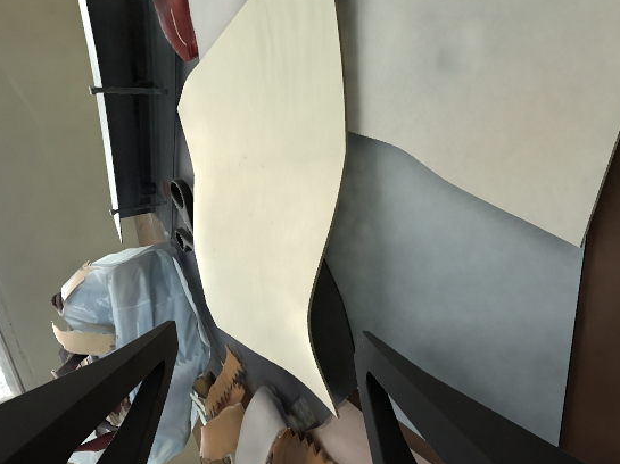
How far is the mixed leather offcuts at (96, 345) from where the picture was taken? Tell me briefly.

313 millimetres or so.

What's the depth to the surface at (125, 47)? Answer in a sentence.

I'd say 293 millimetres.

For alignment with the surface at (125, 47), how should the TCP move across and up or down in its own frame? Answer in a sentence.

The gripper should go 144 millimetres left and 125 millimetres up.

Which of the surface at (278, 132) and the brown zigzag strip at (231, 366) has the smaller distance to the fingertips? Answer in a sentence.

It would be the surface at (278, 132).

